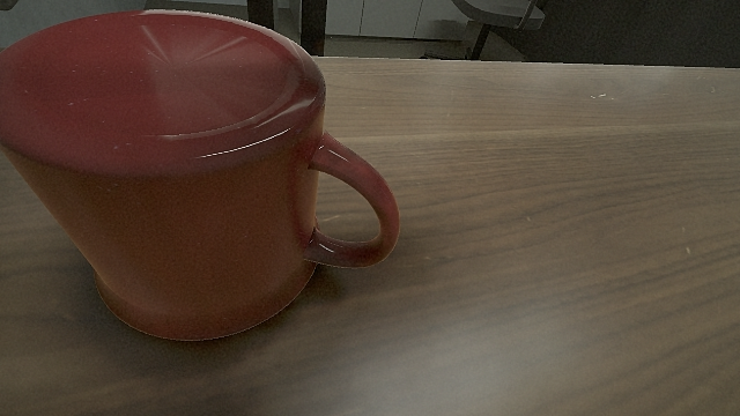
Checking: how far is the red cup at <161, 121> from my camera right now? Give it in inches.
3.2
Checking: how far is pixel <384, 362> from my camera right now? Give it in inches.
5.1
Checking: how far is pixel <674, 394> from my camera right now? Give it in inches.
5.5
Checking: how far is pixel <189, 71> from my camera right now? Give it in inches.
3.8
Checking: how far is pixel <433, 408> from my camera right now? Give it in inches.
4.8
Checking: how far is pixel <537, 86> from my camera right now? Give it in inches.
12.4
